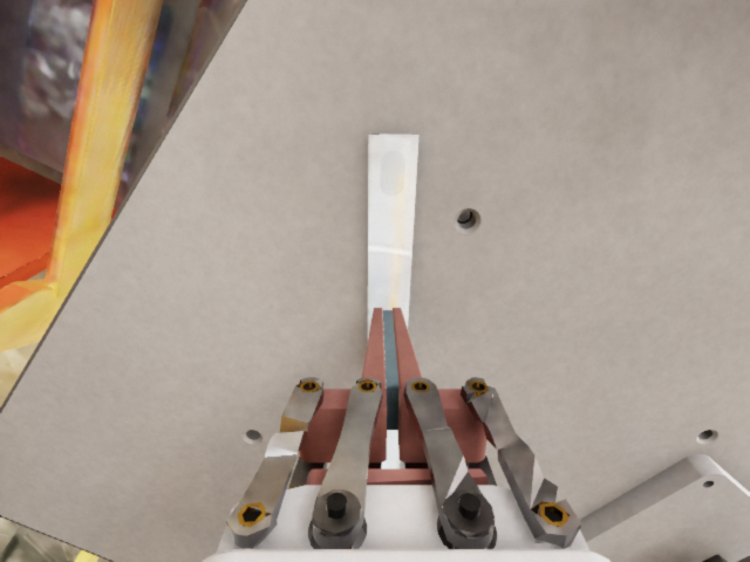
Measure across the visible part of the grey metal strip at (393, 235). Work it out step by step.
True size: about 2.2 cm
Opposite edges: (368, 235), (413, 235)
Size in pixels = 413 - 368 = 45 px
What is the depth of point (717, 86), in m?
0.17
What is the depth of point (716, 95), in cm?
17.1
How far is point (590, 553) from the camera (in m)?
0.08
